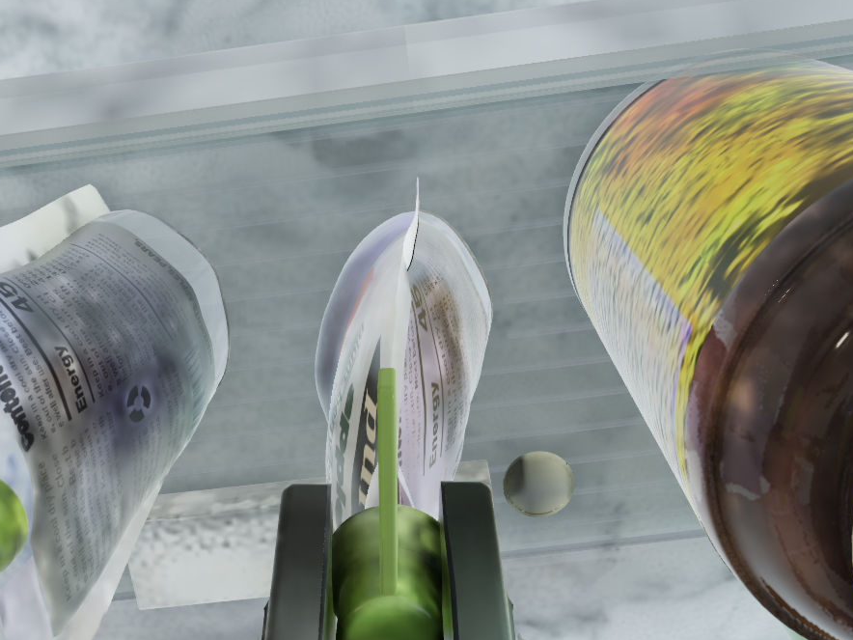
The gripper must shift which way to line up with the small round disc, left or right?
right

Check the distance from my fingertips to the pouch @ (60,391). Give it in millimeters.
75 mm

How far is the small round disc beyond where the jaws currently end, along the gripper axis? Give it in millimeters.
111 mm

